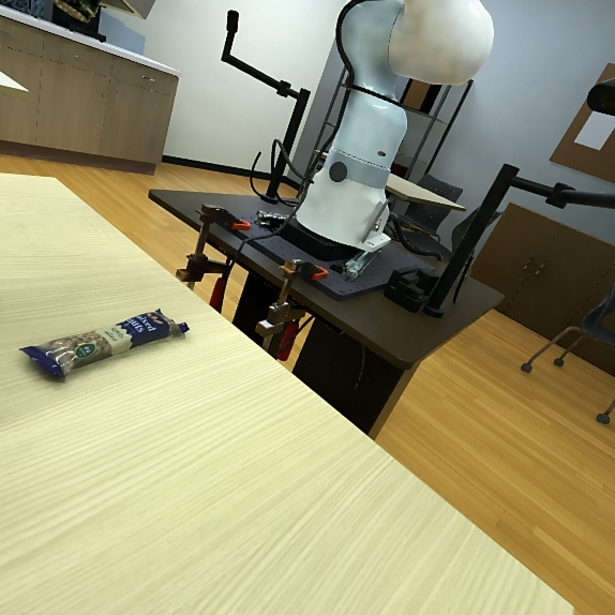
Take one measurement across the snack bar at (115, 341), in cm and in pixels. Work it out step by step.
Physical span: about 15.6 cm
Endpoints: (38, 364), (185, 322)
Span in the image = sqrt((185 - 38)^2 + (364 - 322)^2) = 153 px
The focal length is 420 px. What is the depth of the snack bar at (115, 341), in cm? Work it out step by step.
Depth = focal length * physical span / span in the image = 420 * 15.6 / 153 = 42.8 cm
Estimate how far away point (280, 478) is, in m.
0.347
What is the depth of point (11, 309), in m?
0.413
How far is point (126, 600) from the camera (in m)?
0.236
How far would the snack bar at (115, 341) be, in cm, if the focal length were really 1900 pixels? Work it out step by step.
Depth = focal length * physical span / span in the image = 1900 * 15.6 / 153 = 193.7 cm
